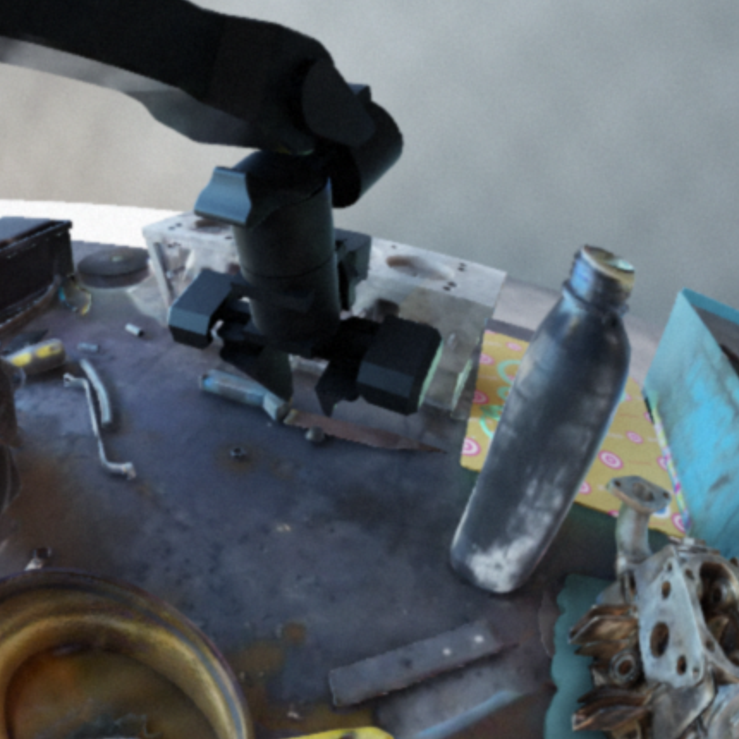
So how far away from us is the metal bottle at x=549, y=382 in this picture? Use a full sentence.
Measured from the camera, the metal bottle at x=549, y=382 is 10.7 inches away.

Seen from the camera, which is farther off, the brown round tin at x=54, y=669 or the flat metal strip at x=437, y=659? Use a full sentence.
Of the brown round tin at x=54, y=669 and the flat metal strip at x=437, y=659, the more distant from the viewpoint is the flat metal strip.

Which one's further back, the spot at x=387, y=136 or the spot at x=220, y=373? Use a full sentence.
Of the spot at x=387, y=136 and the spot at x=220, y=373, the one sitting further away is the spot at x=220, y=373.

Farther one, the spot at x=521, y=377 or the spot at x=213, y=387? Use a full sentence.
From the camera's viewpoint, the farther of the spot at x=521, y=377 and the spot at x=213, y=387 is the spot at x=213, y=387.

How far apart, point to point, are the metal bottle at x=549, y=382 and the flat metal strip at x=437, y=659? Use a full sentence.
The Euclidean distance from the metal bottle at x=549, y=382 to the flat metal strip at x=437, y=659 measures 6.8 inches.

